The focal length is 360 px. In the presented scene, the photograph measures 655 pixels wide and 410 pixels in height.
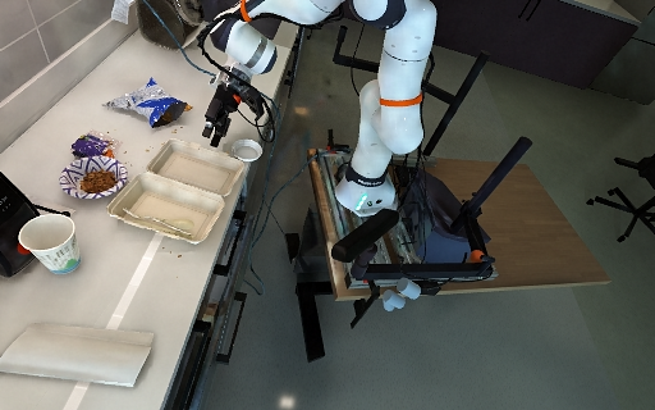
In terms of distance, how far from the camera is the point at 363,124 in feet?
3.371

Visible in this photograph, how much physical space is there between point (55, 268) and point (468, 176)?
4.903 feet

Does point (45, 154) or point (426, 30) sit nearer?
point (426, 30)

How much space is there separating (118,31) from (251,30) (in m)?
0.699

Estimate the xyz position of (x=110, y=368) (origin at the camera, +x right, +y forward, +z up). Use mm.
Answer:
(-398, 657, -299)

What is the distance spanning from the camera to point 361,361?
166.3 centimetres

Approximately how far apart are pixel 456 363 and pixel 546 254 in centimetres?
73.4

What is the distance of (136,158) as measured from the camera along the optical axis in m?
1.010

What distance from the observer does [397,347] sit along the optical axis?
1750 millimetres

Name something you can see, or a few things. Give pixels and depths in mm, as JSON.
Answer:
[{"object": "blue silver snack bag", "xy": [154, 104], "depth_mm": 1093}, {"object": "drawer", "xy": [204, 381], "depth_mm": 892}, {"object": "beige takeaway container", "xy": [177, 192], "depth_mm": 939}, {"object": "folded paper towel", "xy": [95, 349], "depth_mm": 672}, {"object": "patterned paper cup", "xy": [53, 228], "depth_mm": 740}]

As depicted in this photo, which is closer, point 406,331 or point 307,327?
point 307,327

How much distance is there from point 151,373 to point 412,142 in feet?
2.516

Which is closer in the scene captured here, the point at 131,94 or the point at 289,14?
the point at 289,14

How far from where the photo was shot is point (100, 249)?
32.07 inches

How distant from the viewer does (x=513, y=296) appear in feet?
7.006

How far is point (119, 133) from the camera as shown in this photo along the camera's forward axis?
1.054 metres

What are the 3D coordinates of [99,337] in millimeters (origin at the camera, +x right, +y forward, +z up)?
(-444, 696, -258)

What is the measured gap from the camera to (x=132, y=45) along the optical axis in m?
1.357
